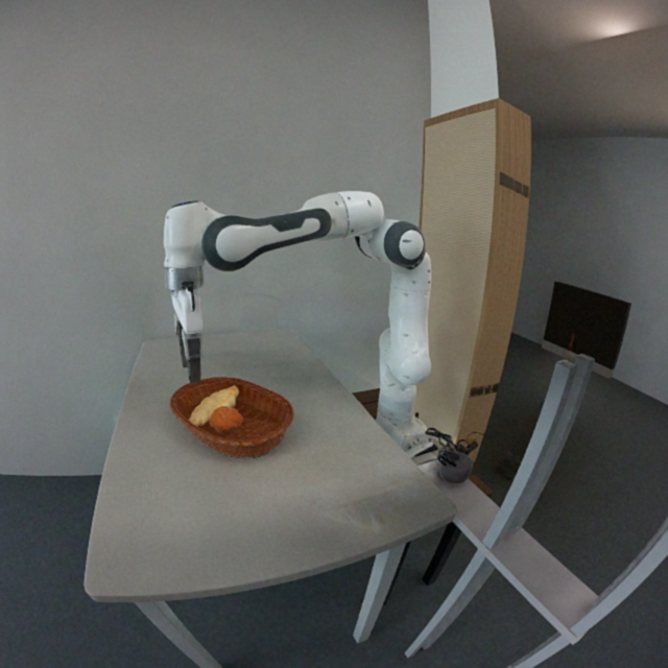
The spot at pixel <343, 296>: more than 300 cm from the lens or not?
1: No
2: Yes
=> 1
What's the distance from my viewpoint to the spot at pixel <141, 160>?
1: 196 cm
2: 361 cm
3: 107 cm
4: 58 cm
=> 3
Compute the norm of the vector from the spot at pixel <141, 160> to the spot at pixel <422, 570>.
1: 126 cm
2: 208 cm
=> 2
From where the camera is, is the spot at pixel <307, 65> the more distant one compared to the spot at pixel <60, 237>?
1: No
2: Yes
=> 2
